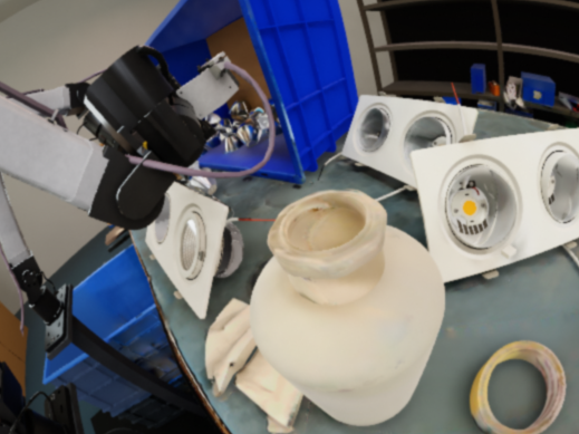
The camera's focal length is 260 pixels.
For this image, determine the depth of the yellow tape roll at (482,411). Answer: ~4.8 in
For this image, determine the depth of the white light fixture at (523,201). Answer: ~8.2 in
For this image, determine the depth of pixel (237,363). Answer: ~9.6 in
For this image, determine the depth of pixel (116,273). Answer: ~36.2 in
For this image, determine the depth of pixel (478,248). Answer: ~9.0 in
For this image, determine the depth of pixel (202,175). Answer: ~8.4 in
